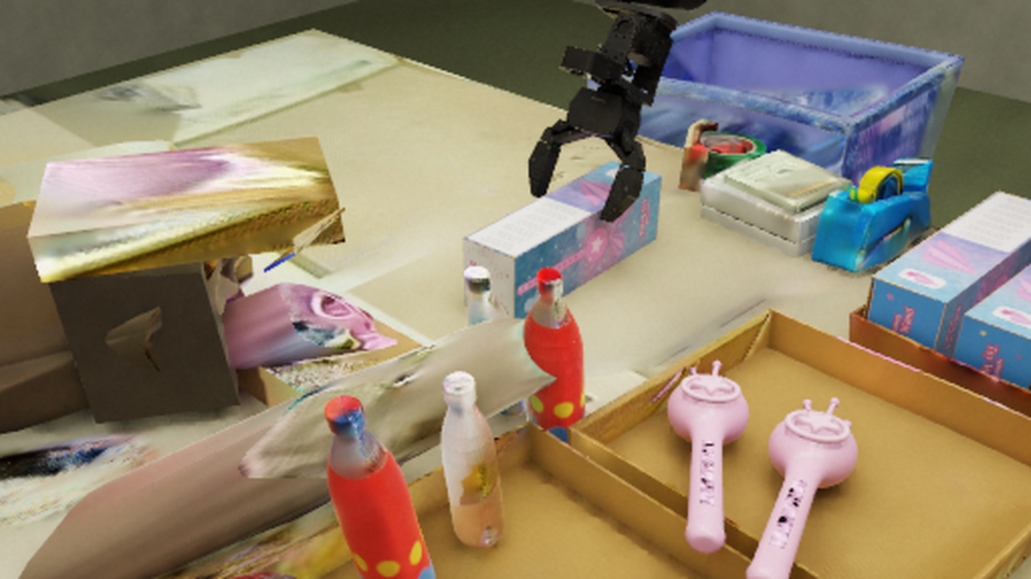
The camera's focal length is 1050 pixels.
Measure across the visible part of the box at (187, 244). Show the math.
Real span ≈ 30.1 cm
Edges: (178, 149), (204, 409)
Apparent span = √((204 − 178)² + (409 − 149)²) = 261 px
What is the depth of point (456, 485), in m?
0.957
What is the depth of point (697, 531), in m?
0.880
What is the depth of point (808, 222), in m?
1.434
